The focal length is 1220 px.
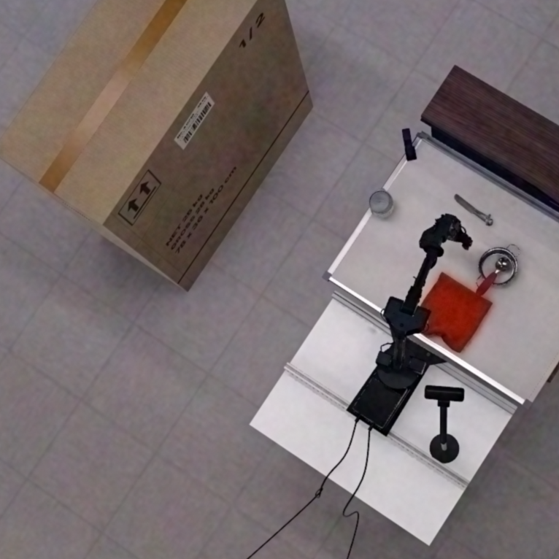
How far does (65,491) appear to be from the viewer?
12.986 feet

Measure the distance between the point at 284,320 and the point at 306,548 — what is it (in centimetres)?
72.8

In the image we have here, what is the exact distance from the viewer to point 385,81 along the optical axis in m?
4.055

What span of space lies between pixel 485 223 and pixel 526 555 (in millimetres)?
1152

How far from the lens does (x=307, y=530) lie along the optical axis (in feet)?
12.557

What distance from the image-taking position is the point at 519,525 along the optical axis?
12.269ft

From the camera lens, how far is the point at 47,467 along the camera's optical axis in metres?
3.981

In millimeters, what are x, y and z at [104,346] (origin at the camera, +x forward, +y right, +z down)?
(4027, -576, 220)

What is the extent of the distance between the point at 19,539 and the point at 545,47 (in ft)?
7.711

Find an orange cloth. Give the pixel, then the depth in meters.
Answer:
[448,301], 3.148 meters

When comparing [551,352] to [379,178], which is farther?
[379,178]

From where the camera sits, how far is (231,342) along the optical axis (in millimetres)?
3969

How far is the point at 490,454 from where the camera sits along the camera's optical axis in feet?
12.435

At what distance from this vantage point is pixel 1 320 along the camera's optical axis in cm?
409.3

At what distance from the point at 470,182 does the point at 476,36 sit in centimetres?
101.3

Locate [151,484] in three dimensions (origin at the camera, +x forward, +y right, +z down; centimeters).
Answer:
(392.3, -41.1, 65.7)

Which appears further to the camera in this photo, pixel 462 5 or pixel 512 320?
pixel 462 5
